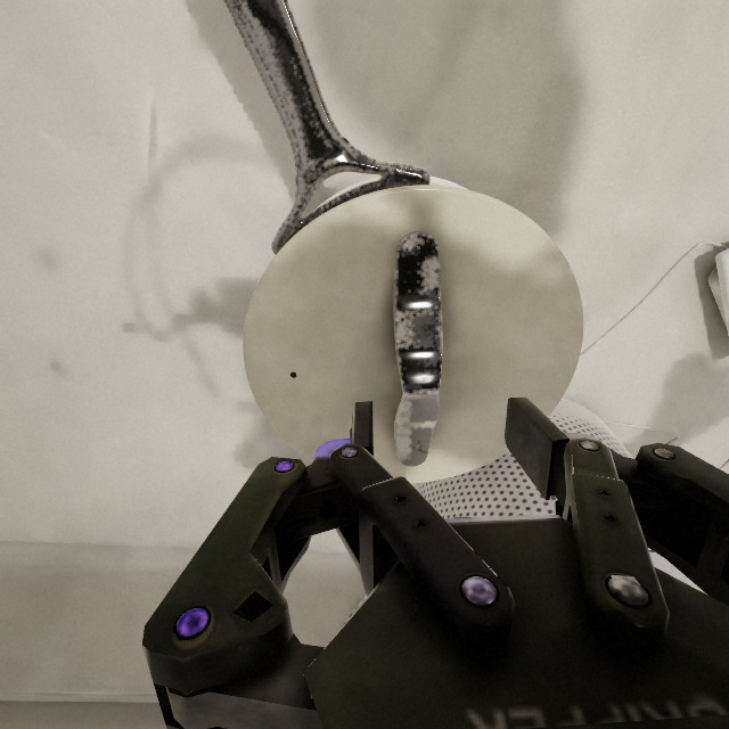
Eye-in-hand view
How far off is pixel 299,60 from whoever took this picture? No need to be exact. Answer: ~17 centimeters
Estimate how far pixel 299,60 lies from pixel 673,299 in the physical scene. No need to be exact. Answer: ~35 centimeters
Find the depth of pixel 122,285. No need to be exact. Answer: ~33 centimeters
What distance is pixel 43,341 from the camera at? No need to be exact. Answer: ~36 centimeters
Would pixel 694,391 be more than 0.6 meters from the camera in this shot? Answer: no
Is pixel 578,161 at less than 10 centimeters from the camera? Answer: no
